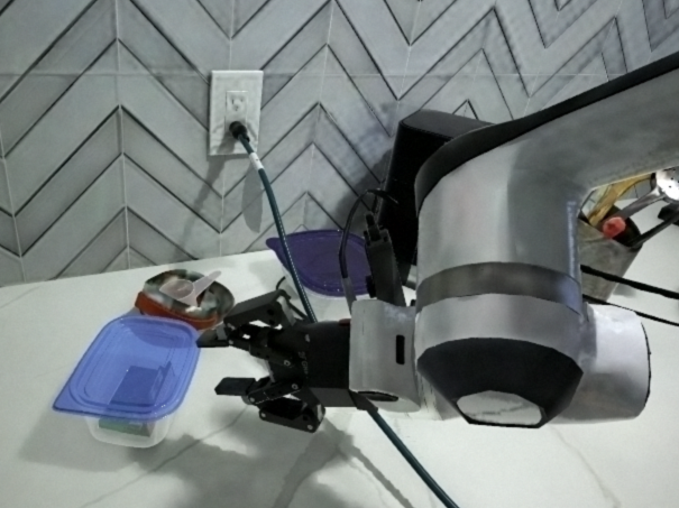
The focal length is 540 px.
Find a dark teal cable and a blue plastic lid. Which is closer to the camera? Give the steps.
Dark teal cable: at (254, 214), depth ~ 82.2 cm
Blue plastic lid: at (104, 368), depth ~ 56.6 cm
Depths: 56.6 < 82.2
Answer: blue plastic lid
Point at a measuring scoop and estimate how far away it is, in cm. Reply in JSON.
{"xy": [183, 293], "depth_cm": 75.5}
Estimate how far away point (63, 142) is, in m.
0.71
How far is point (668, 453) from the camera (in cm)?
63.4
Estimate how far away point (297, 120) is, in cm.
83.8
